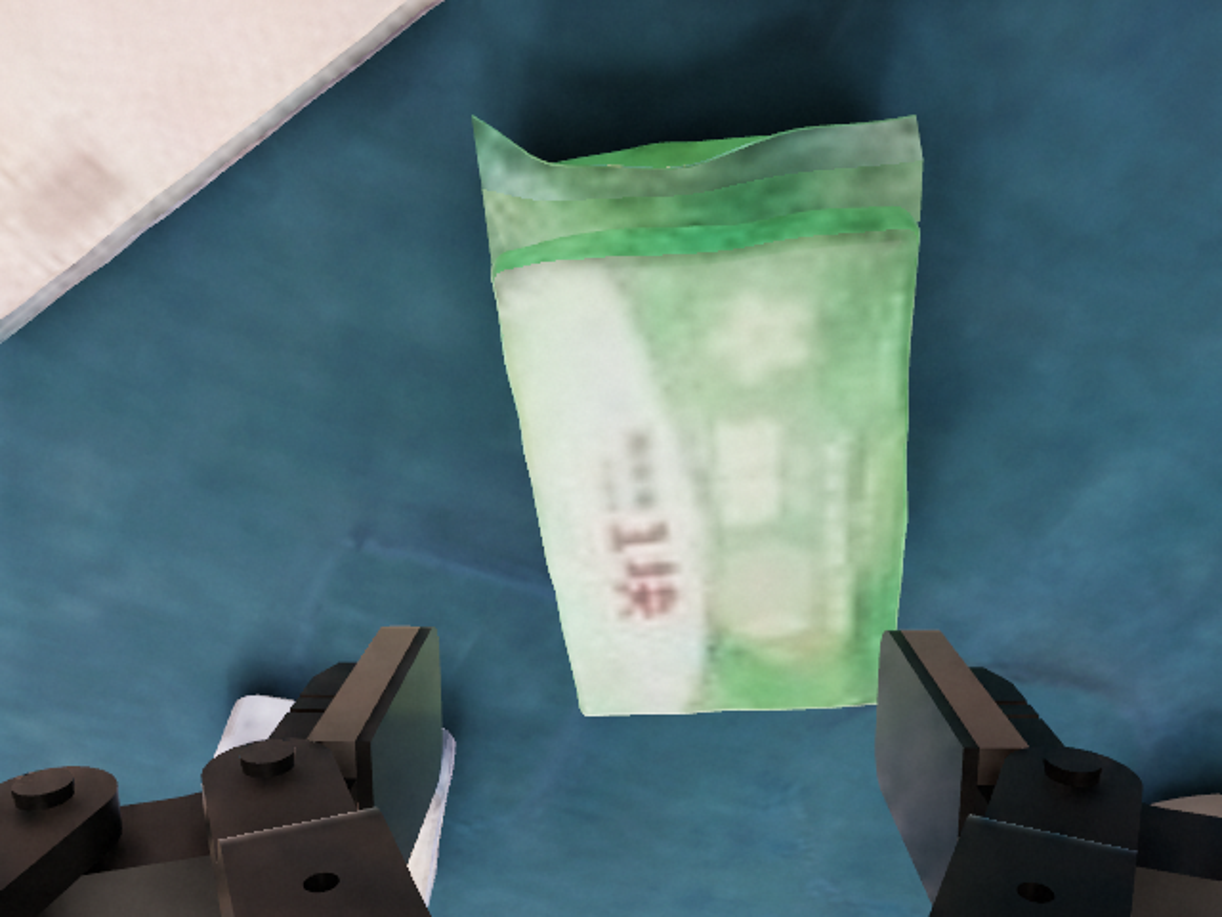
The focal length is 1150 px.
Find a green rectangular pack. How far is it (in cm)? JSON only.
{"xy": [718, 362], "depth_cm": 18.8}
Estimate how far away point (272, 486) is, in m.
0.26
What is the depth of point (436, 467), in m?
0.26
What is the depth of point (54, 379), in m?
0.24
